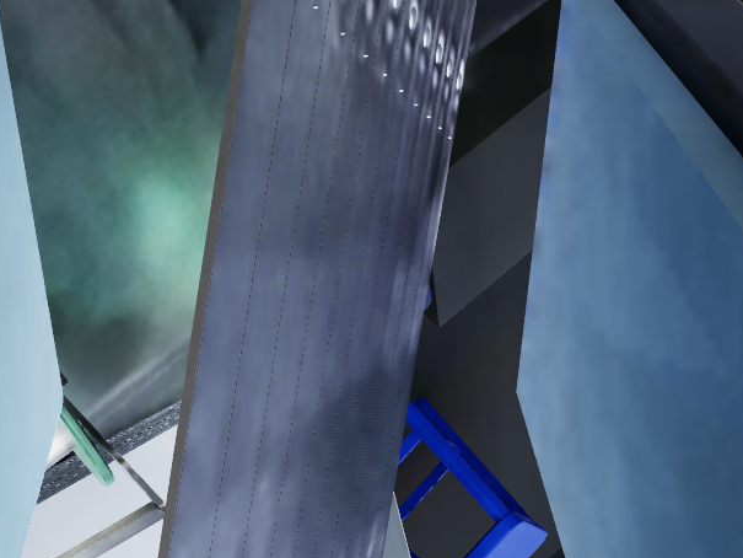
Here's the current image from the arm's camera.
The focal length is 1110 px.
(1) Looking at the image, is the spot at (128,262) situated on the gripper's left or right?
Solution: To bring the tool in line with the spot at (128,262), nudge it left.
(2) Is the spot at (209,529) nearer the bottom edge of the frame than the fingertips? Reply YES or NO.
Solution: YES.
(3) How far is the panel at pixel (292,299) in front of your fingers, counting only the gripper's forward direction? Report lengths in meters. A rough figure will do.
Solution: Along where the gripper points, the separation between its tips and the panel at pixel (292,299) is 0.06 meters.
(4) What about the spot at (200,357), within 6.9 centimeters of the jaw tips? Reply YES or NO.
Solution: YES
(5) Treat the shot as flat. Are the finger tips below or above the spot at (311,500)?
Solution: In the shot, the finger tips are above the spot at (311,500).
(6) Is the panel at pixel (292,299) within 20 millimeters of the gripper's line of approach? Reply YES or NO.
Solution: NO
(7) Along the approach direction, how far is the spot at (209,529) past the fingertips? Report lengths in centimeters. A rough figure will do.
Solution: To be level with the spot at (209,529), the gripper must still advance 3 centimeters.
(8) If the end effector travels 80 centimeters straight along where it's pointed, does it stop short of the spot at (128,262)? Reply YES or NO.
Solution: NO
